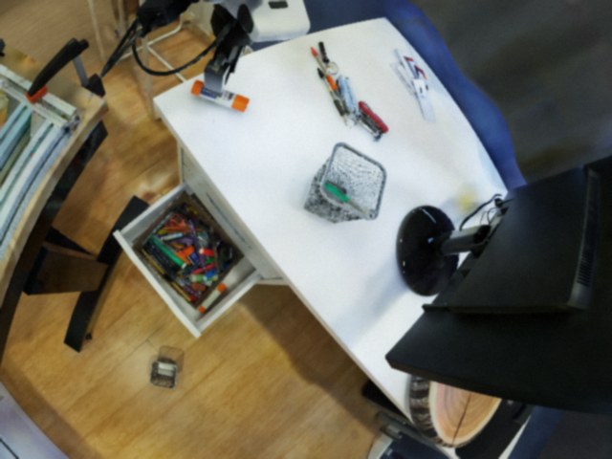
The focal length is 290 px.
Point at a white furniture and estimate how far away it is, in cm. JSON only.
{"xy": [187, 175], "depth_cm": 60.8}
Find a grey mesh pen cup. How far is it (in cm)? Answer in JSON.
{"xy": [328, 200], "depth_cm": 38.5}
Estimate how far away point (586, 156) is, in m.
0.445
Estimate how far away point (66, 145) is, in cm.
31.0
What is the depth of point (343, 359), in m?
1.259
